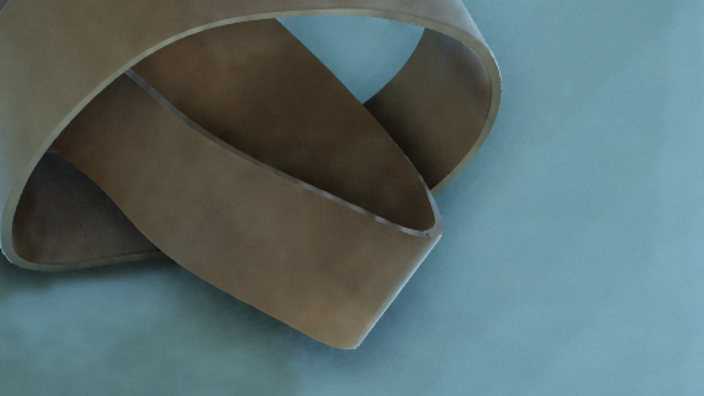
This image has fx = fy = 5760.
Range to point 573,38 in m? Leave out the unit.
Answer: 0.525
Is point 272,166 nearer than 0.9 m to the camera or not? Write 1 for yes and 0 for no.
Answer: 1
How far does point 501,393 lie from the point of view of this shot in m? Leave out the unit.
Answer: 0.488
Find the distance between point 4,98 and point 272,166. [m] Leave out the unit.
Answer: 0.030
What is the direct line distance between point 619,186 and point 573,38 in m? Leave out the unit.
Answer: 0.020
